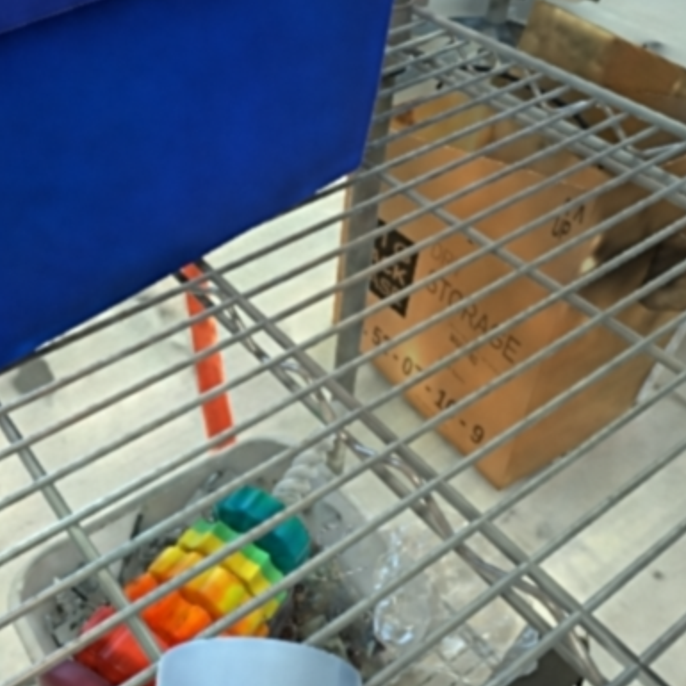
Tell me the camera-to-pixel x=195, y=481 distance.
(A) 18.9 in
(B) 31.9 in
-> B
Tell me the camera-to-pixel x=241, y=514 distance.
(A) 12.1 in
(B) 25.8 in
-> B
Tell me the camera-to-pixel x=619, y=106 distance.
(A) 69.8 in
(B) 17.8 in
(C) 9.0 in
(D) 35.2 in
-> B
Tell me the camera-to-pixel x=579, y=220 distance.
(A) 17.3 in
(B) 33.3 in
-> B
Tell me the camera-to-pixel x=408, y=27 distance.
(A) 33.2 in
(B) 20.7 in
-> B
